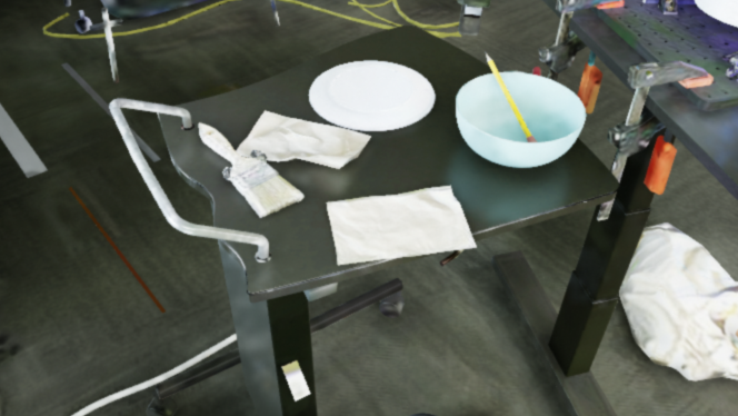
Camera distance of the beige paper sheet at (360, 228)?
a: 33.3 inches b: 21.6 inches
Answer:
a
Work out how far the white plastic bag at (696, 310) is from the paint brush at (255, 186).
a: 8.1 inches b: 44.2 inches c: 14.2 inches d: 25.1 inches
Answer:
b
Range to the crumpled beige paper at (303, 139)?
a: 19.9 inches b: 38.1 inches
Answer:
b
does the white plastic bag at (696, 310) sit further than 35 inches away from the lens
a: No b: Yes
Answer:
b
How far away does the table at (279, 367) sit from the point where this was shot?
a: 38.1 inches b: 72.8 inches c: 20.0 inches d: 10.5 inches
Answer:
a
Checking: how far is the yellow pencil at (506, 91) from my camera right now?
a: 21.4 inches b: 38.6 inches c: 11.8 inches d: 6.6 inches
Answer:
b
